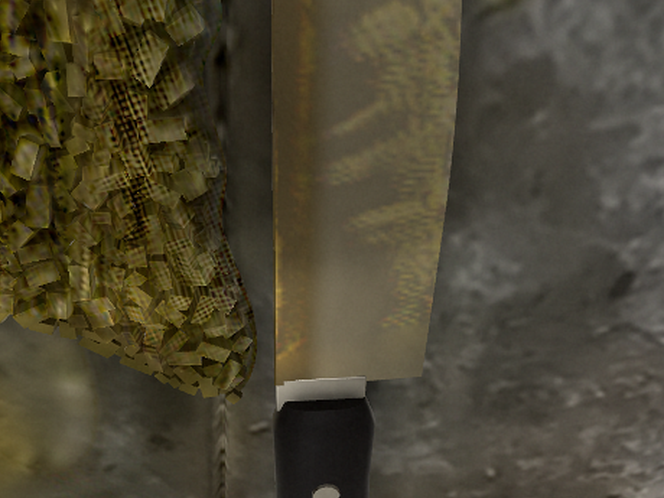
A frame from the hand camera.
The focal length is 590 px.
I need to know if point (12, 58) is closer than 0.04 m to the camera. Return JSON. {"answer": false}
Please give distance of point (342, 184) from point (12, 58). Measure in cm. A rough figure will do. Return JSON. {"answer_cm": 4}
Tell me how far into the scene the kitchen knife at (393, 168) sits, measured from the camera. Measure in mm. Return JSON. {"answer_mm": 71}
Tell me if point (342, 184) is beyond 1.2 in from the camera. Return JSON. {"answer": true}
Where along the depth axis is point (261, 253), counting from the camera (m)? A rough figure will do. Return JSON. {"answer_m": 0.08}
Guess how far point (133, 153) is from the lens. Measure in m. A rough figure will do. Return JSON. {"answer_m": 0.07}
